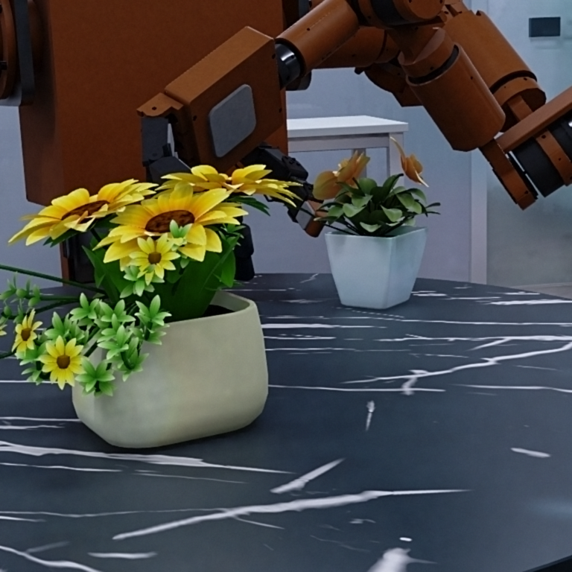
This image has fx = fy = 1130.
distance camera the surface at column 22, row 115 Around 1395 millimetres.
The white pot at column 381, row 273: how much farther than the surface at column 135, row 557? Around 486 millimetres.
From where the camera sits, does the surface at column 196, row 520 lie nearer than the surface at column 187, row 168? Yep.
Camera-to-surface at column 398, row 10 range? Around 1178 millimetres.
Give an estimate of the distance between the white pot at column 381, row 273 and the surface at column 22, row 115. Around 595 millimetres.
If I'm looking through this camera, how far away is the surface at column 232, row 496? Around 600 millimetres.
Estimate depth: the surface at column 452, row 39. Around 1446 millimetres.
